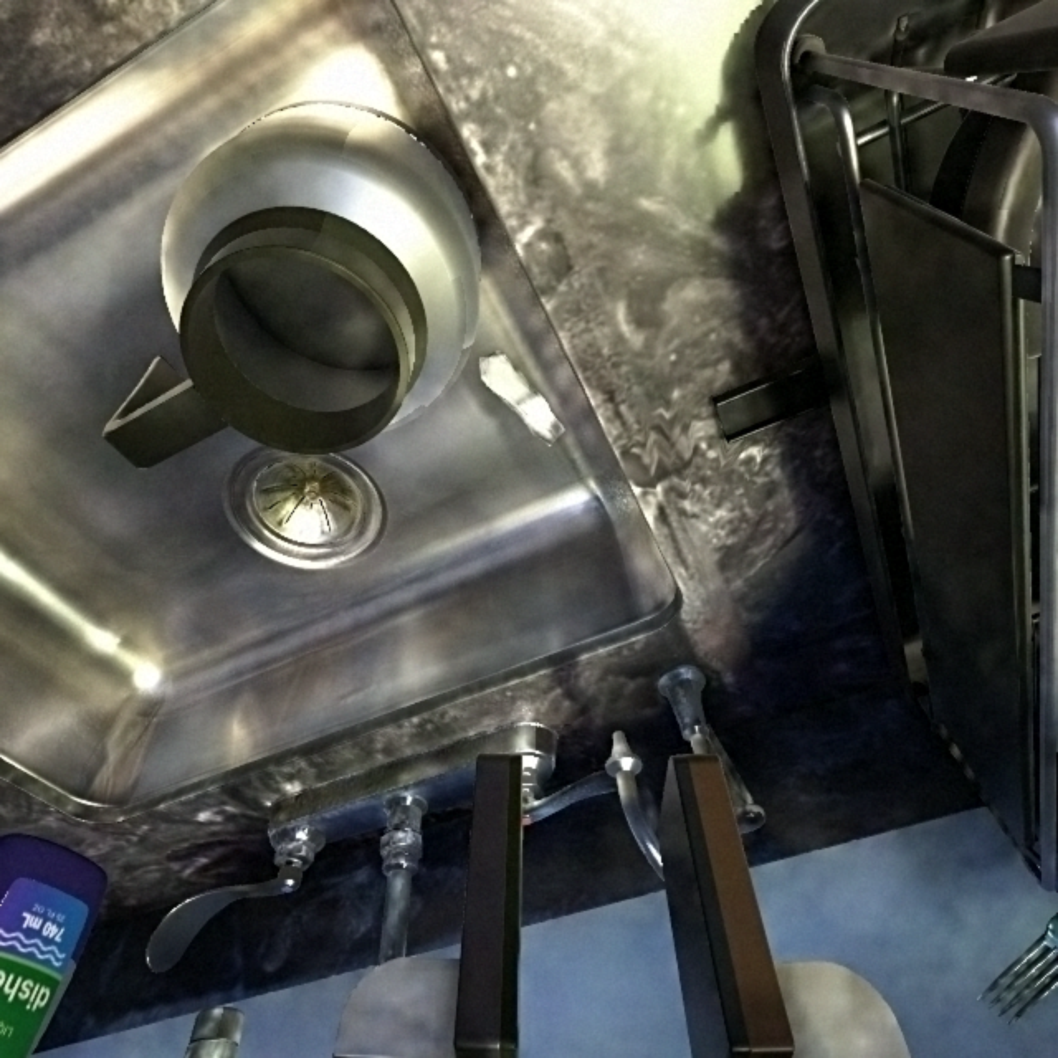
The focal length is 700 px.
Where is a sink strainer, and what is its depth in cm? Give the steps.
Location: (301, 488)
Edges: (254, 501), (363, 501)
Span in the image = 363 - 254 = 109 px
Real span ~ 8.8 cm
Distance from the camera = focal length * real span / span in the image = 700 * 8.8 / 109 = 56.5 cm
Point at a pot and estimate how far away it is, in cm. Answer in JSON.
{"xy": [381, 248], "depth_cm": 31.7}
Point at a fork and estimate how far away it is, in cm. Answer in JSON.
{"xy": [1052, 928], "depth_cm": 33.4}
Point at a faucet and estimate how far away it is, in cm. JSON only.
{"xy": [427, 771], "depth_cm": 52.3}
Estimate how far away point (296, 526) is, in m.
0.599
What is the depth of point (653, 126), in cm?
27.9
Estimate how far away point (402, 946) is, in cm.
45.5
